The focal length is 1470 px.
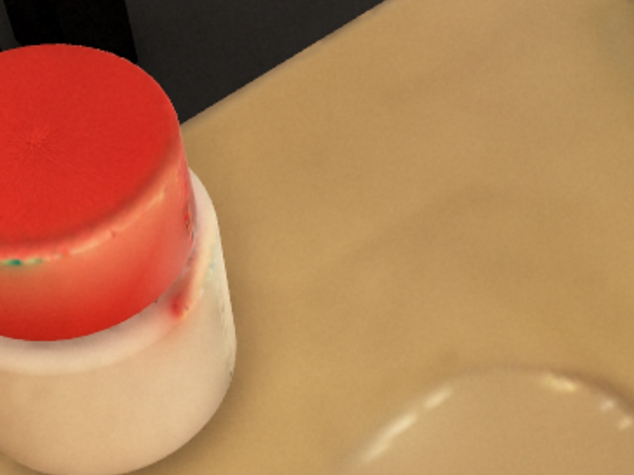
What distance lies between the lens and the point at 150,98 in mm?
200

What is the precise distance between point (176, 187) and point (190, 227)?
0.011 meters

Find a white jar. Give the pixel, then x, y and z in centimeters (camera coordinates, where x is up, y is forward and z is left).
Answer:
[61, 392], at (-2.2, 20.4, 3.5)

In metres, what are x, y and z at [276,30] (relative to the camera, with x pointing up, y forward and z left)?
(0.147, 1.037, 0.029)

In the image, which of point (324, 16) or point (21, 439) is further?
point (324, 16)

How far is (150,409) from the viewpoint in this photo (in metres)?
0.214

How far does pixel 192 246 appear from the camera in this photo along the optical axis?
20.7 centimetres

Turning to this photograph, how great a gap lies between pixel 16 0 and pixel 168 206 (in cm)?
83.5

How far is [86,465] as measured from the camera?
0.727 feet

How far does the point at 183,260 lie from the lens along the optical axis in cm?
20.5

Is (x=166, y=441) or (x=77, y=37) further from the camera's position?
(x=77, y=37)

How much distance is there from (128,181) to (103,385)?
3.1 cm

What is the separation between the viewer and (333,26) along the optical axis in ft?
3.400

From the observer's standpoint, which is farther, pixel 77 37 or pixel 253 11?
pixel 253 11

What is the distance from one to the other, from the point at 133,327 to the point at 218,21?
0.861 m

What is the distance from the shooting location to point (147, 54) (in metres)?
1.030

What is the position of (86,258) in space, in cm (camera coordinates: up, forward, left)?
(-0.3, 18.7, 2.9)

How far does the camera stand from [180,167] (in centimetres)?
19.6
